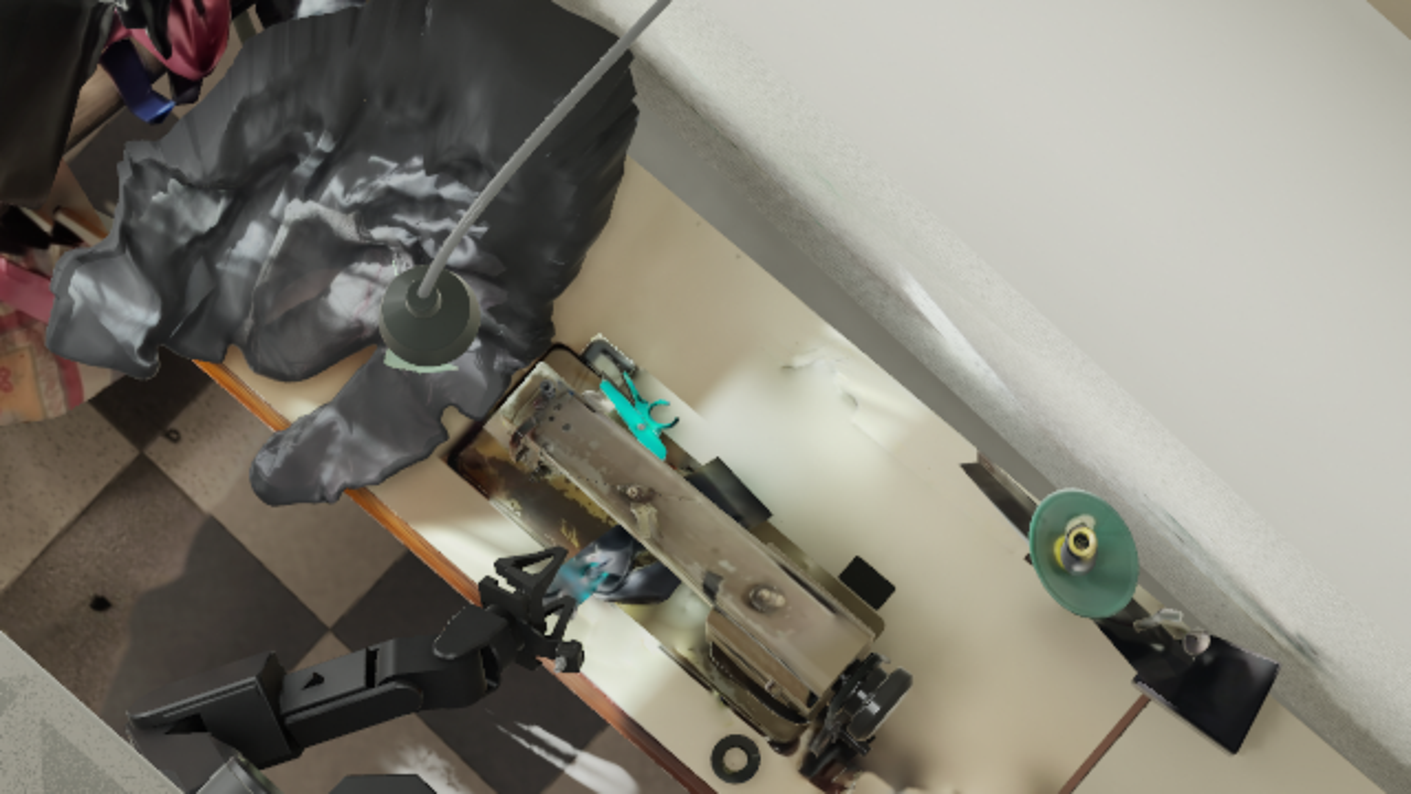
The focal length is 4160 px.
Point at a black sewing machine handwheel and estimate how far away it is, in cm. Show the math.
Pixel: (867, 711)
Edge pixels: (846, 731), (901, 667)
Apparent span = sqrt((901 - 846)**2 + (731 - 667)**2) = 84 px
Real span ~ 8.9 cm
Distance from the camera = focal length * real span / apparent span = 4160 * 8.9 / 84 = 440.8 cm
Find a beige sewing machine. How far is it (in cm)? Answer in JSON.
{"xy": [580, 499], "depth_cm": 459.9}
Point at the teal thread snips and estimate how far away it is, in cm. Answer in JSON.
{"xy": [609, 387], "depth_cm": 461.2}
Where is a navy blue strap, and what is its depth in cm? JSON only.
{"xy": [131, 71], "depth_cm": 467.2}
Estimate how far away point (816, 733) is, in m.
4.548
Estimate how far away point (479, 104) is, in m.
4.581
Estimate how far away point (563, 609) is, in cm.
450.9
